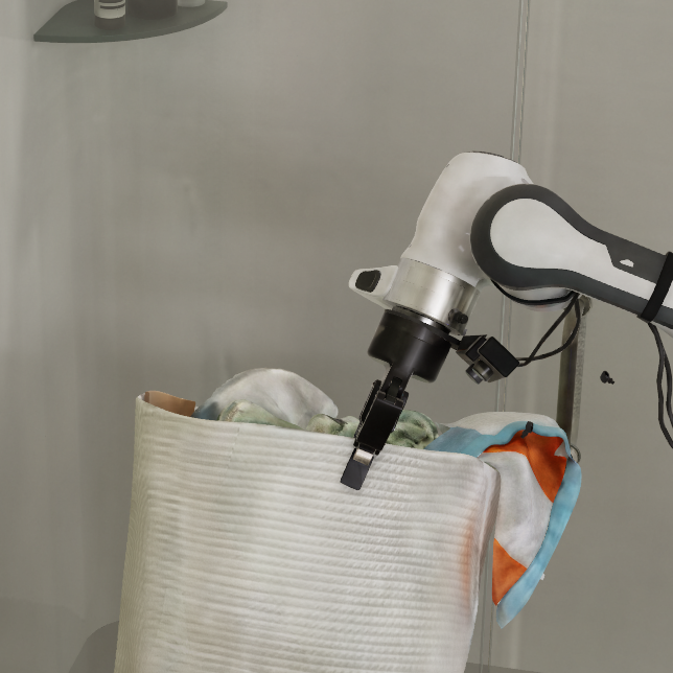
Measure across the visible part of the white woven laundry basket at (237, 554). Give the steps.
True span ≈ 37.4 cm
Opposite edges: (124, 567), (477, 611)
Span in pixels = √((477 − 124)² + (611 − 567)²) = 356 px
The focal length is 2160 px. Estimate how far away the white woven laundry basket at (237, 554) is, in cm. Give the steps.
Distance = focal length × true span ÷ span in pixels = 2160 × 37.4 ÷ 356 = 226.9 cm
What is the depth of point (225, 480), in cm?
216.3
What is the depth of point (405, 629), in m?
2.181
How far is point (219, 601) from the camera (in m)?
2.167
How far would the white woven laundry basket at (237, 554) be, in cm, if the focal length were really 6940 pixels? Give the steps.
Distance = focal length × true span ÷ span in pixels = 6940 × 37.4 ÷ 356 = 729.1 cm
